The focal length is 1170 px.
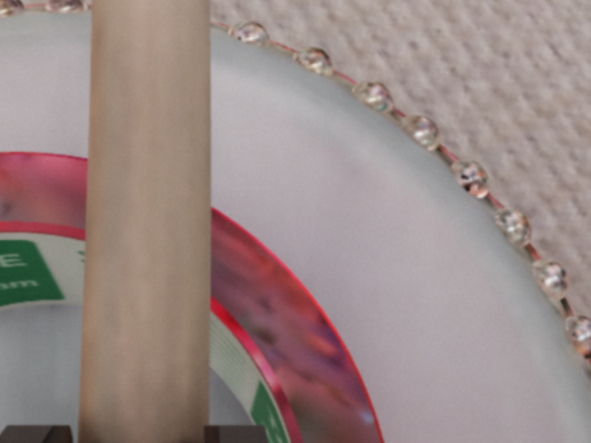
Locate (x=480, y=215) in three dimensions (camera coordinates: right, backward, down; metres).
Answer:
(0.036, -0.232, -0.001)

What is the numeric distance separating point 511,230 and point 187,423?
11.8 centimetres

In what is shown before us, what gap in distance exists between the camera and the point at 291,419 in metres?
0.159

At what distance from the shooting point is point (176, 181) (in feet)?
0.450

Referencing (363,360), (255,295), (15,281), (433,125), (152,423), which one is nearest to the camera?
(152,423)

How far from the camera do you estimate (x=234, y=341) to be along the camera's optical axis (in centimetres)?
16.6

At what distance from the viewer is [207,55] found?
14.6cm

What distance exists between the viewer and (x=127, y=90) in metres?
0.139

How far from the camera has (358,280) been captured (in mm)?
218

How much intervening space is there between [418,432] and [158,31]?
0.100 meters

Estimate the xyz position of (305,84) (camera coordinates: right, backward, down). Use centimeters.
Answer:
(0.2, -23.2, -2.7)

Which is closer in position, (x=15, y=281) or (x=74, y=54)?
(x=15, y=281)

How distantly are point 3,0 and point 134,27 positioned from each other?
10.8 centimetres

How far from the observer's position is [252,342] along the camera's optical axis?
0.532ft

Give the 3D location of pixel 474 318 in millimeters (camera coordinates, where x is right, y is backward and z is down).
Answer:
(33, -217, 18)

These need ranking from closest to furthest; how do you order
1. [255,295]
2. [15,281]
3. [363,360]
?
[255,295] < [15,281] < [363,360]

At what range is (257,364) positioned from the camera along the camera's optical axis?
16.1cm

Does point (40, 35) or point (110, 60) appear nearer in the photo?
point (110, 60)

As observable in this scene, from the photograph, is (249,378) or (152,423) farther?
(249,378)

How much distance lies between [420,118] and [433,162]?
0.010m

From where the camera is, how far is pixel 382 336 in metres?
0.215

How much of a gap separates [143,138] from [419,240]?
94 mm

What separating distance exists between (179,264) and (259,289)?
3.2 cm
